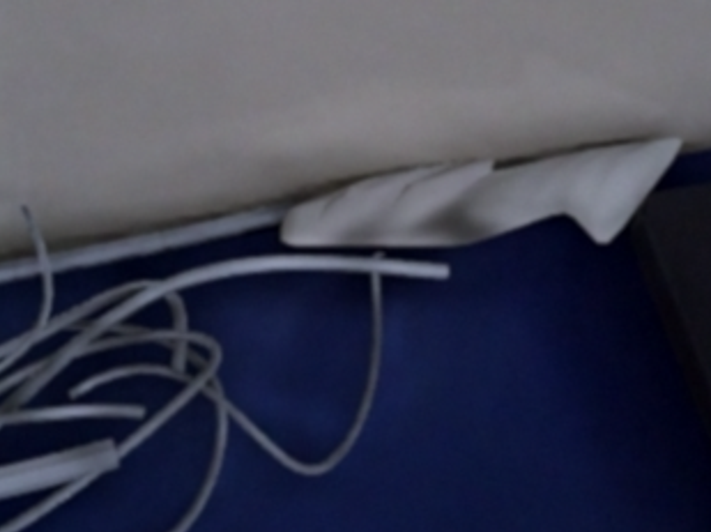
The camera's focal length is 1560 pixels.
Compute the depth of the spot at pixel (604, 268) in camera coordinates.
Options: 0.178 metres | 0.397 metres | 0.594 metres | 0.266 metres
0.397 metres
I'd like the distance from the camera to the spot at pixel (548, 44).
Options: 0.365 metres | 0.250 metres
0.365 metres
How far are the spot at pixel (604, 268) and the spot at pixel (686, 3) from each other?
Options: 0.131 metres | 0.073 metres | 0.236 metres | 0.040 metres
0.073 metres
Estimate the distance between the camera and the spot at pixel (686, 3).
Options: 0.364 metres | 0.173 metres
0.364 metres
